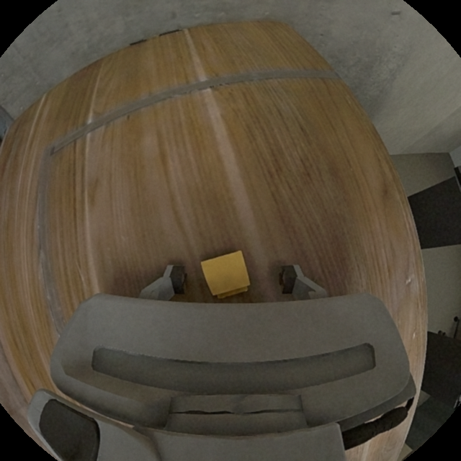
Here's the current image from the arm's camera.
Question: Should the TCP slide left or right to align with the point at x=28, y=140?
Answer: Left

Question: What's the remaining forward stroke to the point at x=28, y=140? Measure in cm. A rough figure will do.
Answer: Roughly 14 cm

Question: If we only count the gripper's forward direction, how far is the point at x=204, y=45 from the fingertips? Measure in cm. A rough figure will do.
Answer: Roughly 22 cm

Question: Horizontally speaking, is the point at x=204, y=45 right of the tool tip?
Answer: Nope

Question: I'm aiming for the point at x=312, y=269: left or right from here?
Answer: Right

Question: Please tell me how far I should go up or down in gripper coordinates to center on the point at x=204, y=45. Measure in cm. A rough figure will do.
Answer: Up 27 cm

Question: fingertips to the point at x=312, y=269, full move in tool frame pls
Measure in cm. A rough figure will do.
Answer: Right 8 cm; down 1 cm; forward 1 cm

